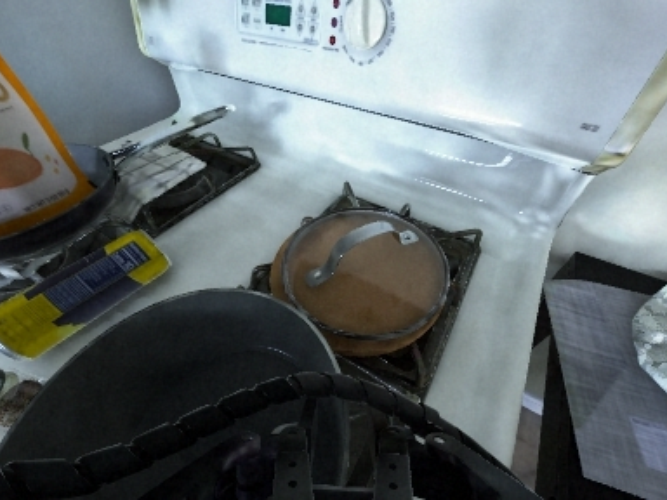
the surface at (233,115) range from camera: 58.0 cm
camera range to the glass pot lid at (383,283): 25.6 cm
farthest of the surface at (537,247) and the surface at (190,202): the surface at (190,202)
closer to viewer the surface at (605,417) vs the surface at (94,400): the surface at (94,400)
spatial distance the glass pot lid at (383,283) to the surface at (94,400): 21.7 cm
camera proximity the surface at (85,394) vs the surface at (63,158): the surface at (85,394)
